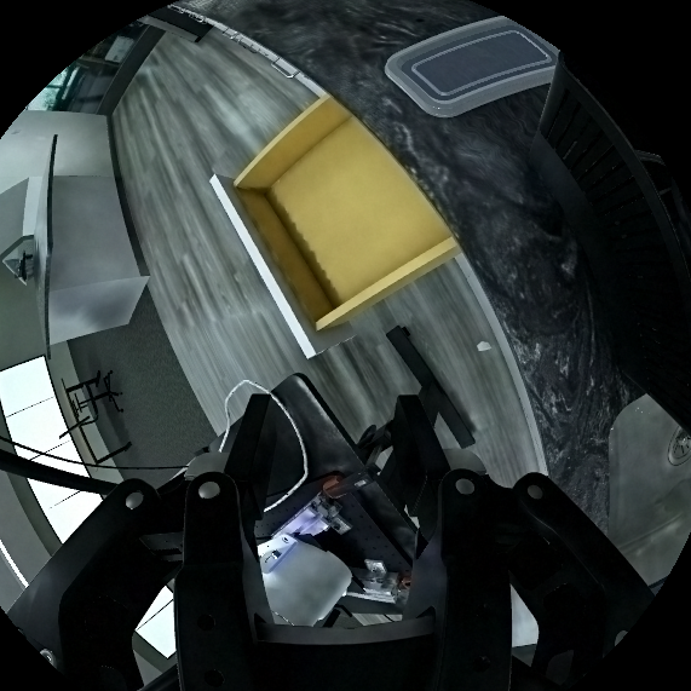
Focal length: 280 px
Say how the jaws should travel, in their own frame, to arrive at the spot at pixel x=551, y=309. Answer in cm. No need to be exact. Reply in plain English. Measured from the fingertips in gripper coordinates, the spot at pixel x=551, y=309 lies 22 centimetres to the right, 2 centimetres up and 13 centimetres forward.
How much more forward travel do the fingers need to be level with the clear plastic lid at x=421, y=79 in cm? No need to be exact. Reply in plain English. 23 centimetres along the approach axis.
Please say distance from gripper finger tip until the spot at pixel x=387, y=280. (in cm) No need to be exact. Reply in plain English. I'd put it at 30 centimetres.
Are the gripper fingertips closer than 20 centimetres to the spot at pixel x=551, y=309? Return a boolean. false
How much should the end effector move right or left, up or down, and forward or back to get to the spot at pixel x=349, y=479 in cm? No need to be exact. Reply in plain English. 3 centimetres to the right, 24 centimetres down and 16 centimetres forward in the hand's frame.
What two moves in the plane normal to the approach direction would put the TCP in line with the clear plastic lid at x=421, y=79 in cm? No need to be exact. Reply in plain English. Shift 11 centimetres to the right and 27 centimetres up.
